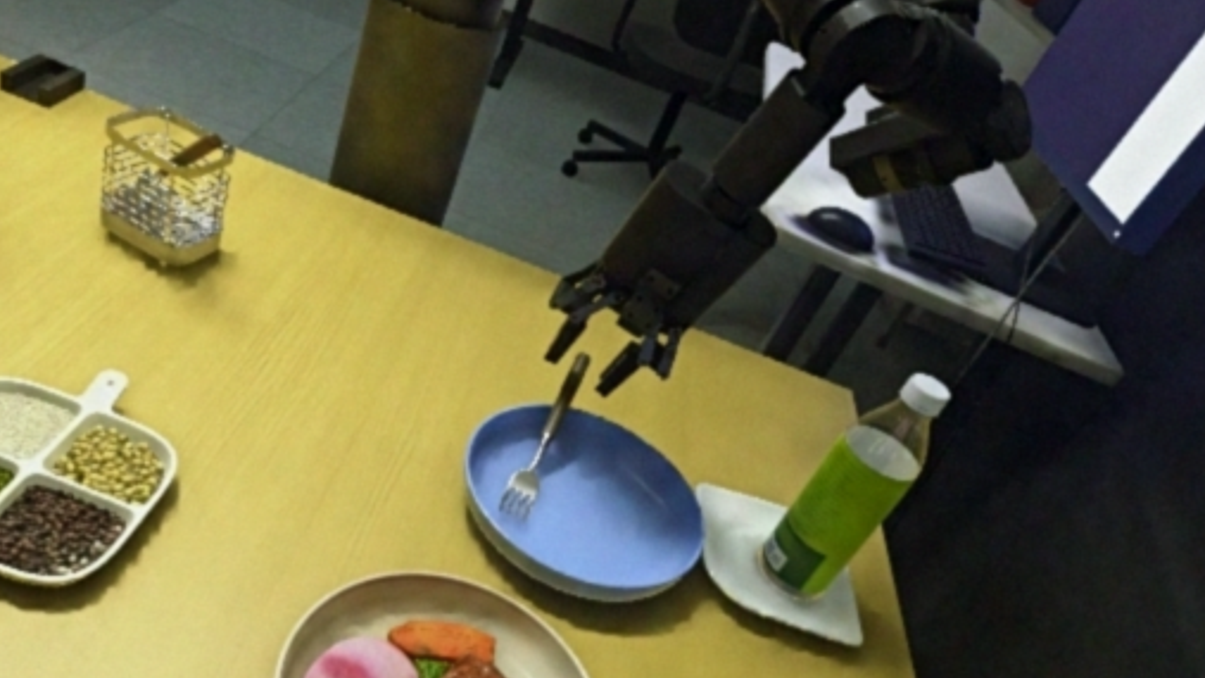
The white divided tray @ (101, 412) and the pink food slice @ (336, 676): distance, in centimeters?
26.9

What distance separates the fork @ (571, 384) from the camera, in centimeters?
83.6

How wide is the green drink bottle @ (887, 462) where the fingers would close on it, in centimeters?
6.2

